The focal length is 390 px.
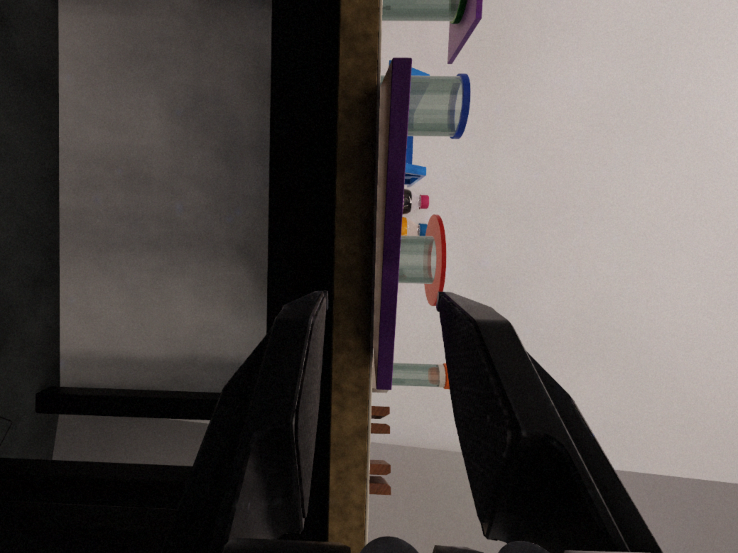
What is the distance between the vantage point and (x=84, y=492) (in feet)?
1.913

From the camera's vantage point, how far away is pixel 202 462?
57mm

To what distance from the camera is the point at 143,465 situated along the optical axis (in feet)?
2.052

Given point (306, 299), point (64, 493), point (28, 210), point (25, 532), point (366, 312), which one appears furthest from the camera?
point (28, 210)

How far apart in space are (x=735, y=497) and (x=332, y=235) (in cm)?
134.7

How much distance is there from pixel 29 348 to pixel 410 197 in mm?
938

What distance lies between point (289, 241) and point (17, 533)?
2.019 ft

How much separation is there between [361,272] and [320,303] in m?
0.049

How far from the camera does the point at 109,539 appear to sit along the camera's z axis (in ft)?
1.597

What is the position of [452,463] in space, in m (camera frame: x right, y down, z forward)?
(0.199, 0.457, 0.997)

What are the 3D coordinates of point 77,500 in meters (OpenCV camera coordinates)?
(-0.451, 0.343, 0.584)

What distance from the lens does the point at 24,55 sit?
77.0 centimetres

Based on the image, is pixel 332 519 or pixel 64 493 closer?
pixel 332 519

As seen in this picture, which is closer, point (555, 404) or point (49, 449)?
point (555, 404)

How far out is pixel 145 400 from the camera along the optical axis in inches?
34.51

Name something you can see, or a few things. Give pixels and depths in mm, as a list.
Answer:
- test tube (430, 370): 426 mm
- cover (455, 47): 373 mm

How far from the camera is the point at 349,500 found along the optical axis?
0.149 m

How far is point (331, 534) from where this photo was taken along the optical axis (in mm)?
150
